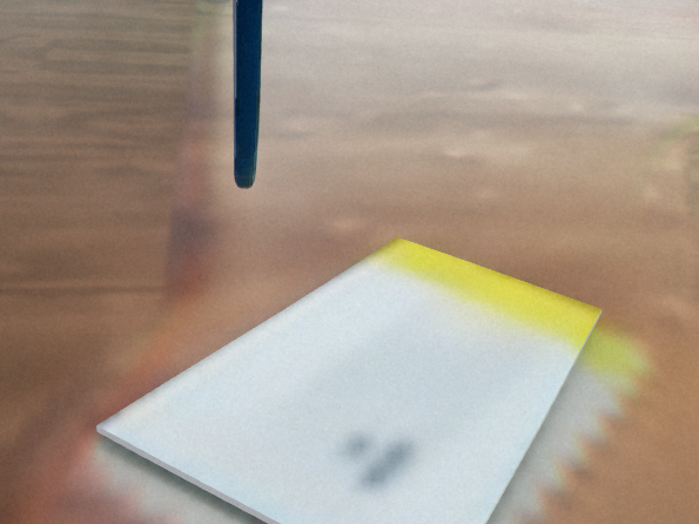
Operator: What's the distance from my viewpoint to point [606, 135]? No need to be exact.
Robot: The scene depth at point [606, 135] is 25 centimeters.
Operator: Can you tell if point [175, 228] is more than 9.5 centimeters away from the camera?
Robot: Yes.
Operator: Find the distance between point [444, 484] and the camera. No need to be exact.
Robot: The distance from the camera to point [444, 484] is 13 centimeters.
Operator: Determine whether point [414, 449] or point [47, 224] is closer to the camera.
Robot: Between point [414, 449] and point [47, 224], the one that comes first in depth is point [414, 449].
